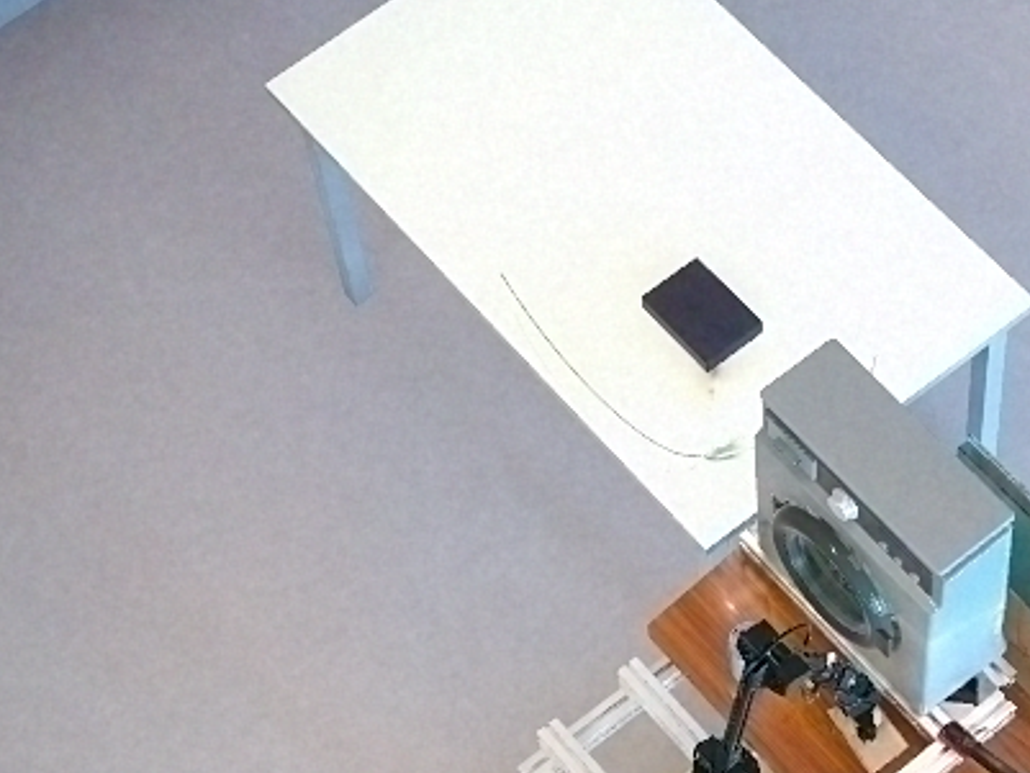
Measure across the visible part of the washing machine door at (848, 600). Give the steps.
Physical span ≈ 27.6 cm
Edges: (773, 506), (891, 654)
Apparent span = sqrt((891 - 773)^2 + (654 - 506)^2) = 189 px
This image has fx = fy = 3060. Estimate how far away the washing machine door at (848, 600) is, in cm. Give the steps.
Depth = focal length * physical span / apparent span = 3060 * 27.6 / 189 = 446.9 cm
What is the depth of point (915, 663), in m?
4.420
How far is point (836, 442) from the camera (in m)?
4.266
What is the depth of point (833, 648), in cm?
465.4
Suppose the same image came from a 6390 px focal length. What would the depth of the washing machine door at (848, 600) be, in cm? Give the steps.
Depth = focal length * physical span / apparent span = 6390 * 27.6 / 189 = 933.1 cm
